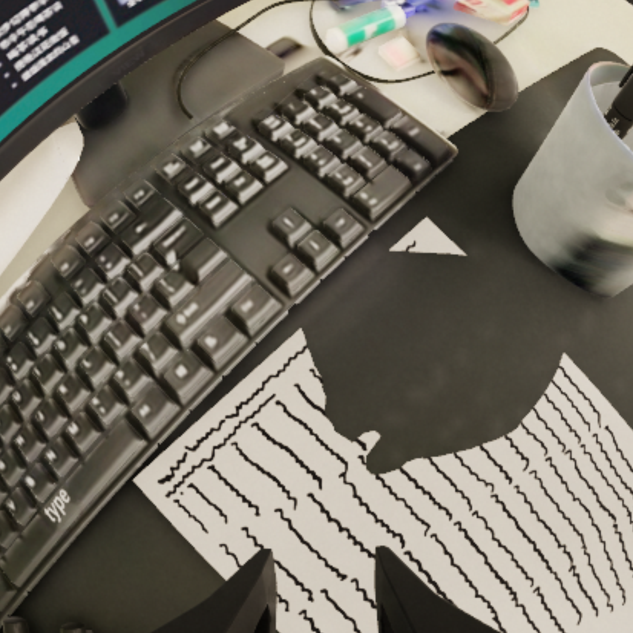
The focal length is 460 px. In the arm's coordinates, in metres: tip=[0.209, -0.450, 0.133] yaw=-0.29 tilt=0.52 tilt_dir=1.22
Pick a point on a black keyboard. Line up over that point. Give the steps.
Black keyboard: at (11, 482)
Spot straight below the gripper: (321, 522)
Offset right in the image ≈ -0.163 m
Offset up in the image ≈ 0.015 m
Image right, in the arm's axes = (cos(yaw), sin(yaw)) = (cos(-0.29), sin(-0.29)) = (0.958, -0.286)
Image up, in the arm's axes = (-sin(yaw), cos(yaw)) = (0.286, 0.958)
Move = offset right * image right + offset up * image up = -0.163 * (0.958, -0.286) + 0.015 * (0.286, 0.958) = (-0.152, 0.061) m
Goal = tip + move = (0.209, -0.450) + (-0.152, 0.061) = (0.057, -0.389) m
Distance to move = sqrt((-0.152)^2 + 0.061^2) = 0.164 m
Lined up before the move (within 0.02 m)? 0.164 >= 0.02, so no
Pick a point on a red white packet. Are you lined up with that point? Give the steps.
Red white packet: at (506, 11)
Spot straight below the gripper: (321, 522)
Offset right in the image ≈ 0.168 m
Offset up in the image ≈ 0.386 m
Image right, in the arm's axes = (cos(yaw), sin(yaw)) = (cos(-0.29), sin(-0.29)) = (0.958, -0.286)
Image up, in the arm's axes = (-sin(yaw), cos(yaw)) = (0.286, 0.958)
Move = offset right * image right + offset up * image up = 0.168 * (0.958, -0.286) + 0.386 * (0.286, 0.958) = (0.271, 0.322) m
Goal = tip + move = (0.209, -0.450) + (0.271, 0.322) = (0.480, -0.128) m
Distance to move = sqrt(0.271^2 + 0.322^2) = 0.421 m
Lined up (within 0.02 m)? 0.421 >= 0.02, so no
